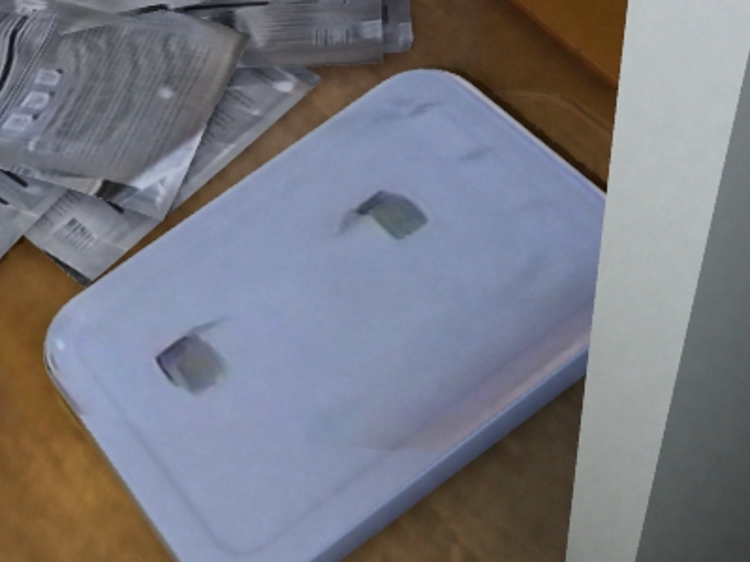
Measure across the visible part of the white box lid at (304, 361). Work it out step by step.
True size ≈ 25.3 cm
Edge pixels: (123, 488), (577, 171)
Size in pixels = √((577 - 123)² + (488 - 171)²) = 554 px
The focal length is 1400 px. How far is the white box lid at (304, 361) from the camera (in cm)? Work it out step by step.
Depth = focal length × true size / size in pixels = 1400 × 25.3 / 554 = 63.9 cm
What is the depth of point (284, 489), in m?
0.592
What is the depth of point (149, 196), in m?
0.694
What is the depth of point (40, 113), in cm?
72.7
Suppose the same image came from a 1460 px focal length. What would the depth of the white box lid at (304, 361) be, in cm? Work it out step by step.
Depth = focal length × true size / size in pixels = 1460 × 25.3 / 554 = 66.7 cm
